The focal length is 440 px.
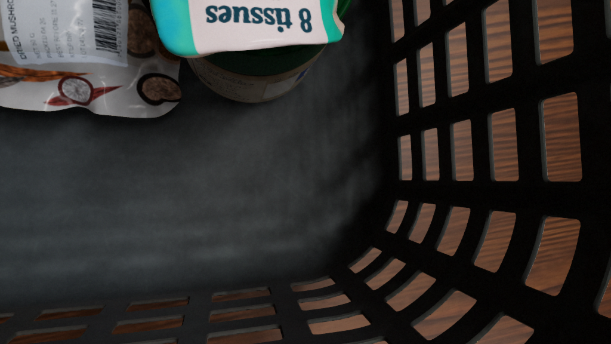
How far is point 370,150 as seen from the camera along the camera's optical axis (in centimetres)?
23.1

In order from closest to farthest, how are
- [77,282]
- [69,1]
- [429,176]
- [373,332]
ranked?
1. [373,332]
2. [69,1]
3. [77,282]
4. [429,176]

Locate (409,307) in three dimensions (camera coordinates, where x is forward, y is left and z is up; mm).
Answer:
(150, -36, -46)

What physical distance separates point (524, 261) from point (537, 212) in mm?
15

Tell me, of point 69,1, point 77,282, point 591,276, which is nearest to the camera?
point 591,276

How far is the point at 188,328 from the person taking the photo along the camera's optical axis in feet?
0.518

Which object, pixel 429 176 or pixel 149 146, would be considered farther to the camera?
pixel 429 176

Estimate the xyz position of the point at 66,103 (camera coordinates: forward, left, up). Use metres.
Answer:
(0.184, 0.100, 0.029)

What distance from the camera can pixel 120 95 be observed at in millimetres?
185

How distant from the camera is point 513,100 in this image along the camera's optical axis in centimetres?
13.7

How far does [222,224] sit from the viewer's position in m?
0.219

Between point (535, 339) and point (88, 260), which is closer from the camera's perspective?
point (535, 339)

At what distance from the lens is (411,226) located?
0.190 metres

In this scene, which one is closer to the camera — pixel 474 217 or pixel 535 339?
pixel 535 339

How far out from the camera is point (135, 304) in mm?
191

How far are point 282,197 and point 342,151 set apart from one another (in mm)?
40

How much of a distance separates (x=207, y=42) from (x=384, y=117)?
0.132m

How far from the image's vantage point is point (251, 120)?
22.3 cm

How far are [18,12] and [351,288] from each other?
0.167m

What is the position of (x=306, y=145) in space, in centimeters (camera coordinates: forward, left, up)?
(22.7, 0.0, 1.4)

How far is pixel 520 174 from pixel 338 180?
10.6 centimetres

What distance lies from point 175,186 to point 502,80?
152 mm

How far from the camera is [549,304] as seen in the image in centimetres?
11.2
